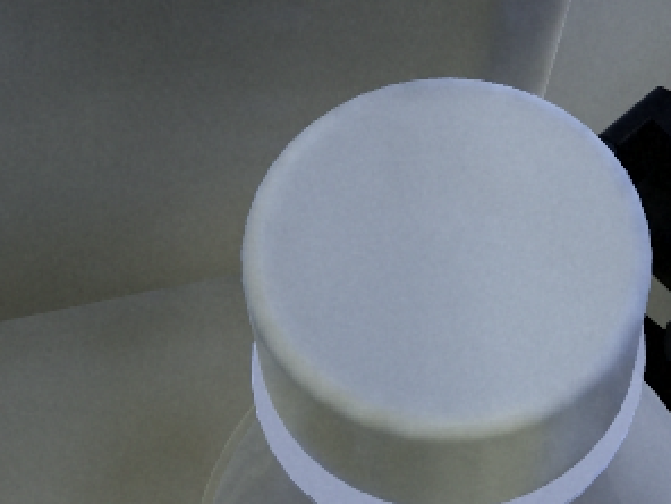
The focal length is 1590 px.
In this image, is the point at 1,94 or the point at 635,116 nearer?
the point at 635,116

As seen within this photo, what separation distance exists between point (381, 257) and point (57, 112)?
191 millimetres

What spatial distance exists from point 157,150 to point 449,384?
21.3 centimetres

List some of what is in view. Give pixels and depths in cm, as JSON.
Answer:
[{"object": "white capped bottle", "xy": [366, 266], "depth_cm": 11.4}]

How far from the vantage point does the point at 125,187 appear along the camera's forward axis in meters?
0.33

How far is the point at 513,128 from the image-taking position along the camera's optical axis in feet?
0.39

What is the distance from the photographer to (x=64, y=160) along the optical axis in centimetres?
31.2

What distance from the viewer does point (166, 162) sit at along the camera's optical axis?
32.1 cm

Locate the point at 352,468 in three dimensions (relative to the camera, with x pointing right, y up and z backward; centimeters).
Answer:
(0.1, -1.6, -11.8)

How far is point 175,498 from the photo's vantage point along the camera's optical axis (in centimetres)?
34.8

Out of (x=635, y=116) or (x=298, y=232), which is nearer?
(x=298, y=232)

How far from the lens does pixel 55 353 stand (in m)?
0.37

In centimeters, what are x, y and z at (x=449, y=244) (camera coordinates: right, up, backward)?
(0.8, 0.1, -11.5)

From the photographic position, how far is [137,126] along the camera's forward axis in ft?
1.00

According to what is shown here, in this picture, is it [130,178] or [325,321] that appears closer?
[325,321]

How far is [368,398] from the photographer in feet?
0.36

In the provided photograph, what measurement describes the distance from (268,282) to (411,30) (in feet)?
0.60
